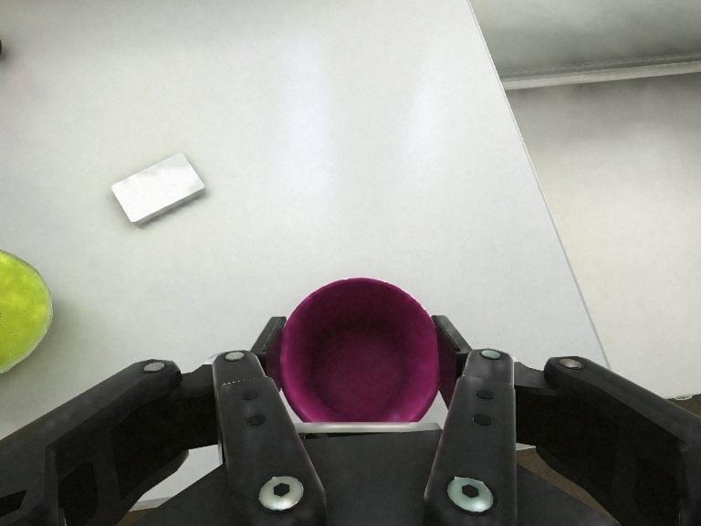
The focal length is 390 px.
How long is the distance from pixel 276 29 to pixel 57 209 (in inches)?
8.27

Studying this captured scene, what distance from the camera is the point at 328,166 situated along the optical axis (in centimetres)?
26.0

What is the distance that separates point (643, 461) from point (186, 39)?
0.367 meters

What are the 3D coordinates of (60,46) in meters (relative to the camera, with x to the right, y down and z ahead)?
(-0.226, -0.169, 0.300)

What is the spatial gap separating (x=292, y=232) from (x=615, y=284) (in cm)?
41.5

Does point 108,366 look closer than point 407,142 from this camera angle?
Yes

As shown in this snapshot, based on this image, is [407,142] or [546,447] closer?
[546,447]

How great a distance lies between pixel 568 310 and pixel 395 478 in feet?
0.654

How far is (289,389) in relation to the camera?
0.132m

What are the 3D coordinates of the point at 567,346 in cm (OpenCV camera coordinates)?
(12.1, 4.7, 21.4)

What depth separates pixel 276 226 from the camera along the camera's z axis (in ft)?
0.791

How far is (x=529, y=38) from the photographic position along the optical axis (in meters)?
0.512

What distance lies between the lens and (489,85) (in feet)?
0.953

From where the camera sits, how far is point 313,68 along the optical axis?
295 millimetres

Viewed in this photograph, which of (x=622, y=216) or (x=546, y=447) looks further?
(x=622, y=216)

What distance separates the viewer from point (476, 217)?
0.246 metres

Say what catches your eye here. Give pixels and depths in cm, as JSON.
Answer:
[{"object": "white rectangular tile", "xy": [165, 182], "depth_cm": 24.6}, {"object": "pink cup", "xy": [380, 376], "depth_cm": 16.1}]

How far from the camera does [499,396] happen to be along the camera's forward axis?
0.075 m
